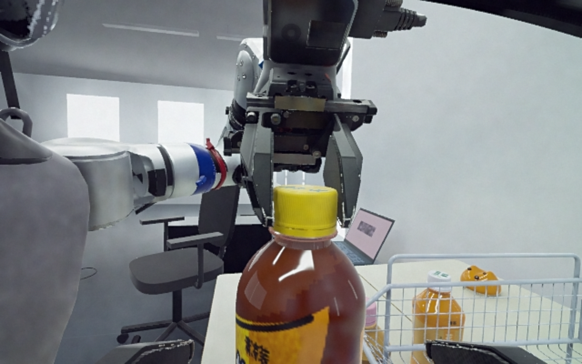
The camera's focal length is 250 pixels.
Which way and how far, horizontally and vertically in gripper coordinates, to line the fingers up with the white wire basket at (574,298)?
right: 9.7 in, then down: 1.3 in
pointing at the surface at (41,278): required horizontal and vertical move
left: 5.5 in, then up: 0.4 in
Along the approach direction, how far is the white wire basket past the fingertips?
5.6 in
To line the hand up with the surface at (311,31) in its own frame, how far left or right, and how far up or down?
right: 0.2 in, then up: 5.7 in
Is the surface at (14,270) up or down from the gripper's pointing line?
up
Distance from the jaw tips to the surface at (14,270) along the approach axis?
1.1 in
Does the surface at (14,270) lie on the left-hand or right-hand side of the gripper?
left
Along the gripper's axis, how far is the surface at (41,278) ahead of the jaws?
1.8 in
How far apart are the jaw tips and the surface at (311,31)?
5.9 in
